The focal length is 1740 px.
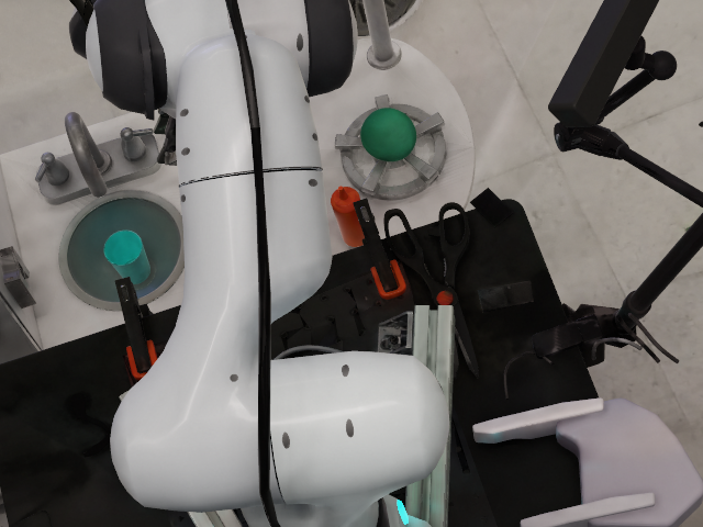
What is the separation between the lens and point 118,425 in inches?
51.31

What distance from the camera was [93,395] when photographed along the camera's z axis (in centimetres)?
179.6

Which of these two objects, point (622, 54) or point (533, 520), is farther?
point (533, 520)

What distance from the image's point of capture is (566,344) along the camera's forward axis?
5.737 ft

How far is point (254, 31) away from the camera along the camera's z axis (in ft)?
4.473

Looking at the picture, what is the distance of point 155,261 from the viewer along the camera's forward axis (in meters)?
2.215

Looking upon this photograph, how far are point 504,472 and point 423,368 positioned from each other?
0.431m

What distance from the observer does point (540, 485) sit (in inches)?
66.77

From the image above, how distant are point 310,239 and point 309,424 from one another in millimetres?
137

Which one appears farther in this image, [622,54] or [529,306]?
[529,306]

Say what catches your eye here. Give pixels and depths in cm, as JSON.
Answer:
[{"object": "green ball", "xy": [388, 137], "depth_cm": 210.1}, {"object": "faucet handle", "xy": [131, 141], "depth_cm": 216.5}, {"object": "tap spout", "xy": [78, 143], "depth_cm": 204.2}, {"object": "black scissors", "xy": [438, 295], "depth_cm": 178.2}, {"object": "teal cup", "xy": [127, 249], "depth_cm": 219.9}]

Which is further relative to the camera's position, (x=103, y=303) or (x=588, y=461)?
(x=103, y=303)

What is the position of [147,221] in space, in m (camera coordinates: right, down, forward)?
(-0.258, -0.054, 2.211)

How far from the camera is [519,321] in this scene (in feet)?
5.821

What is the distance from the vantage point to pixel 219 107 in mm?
1286

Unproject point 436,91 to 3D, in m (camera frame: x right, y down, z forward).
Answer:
(0.107, -0.217, 2.200)

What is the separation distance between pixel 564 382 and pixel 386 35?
0.619m

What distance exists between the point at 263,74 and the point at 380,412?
0.264m
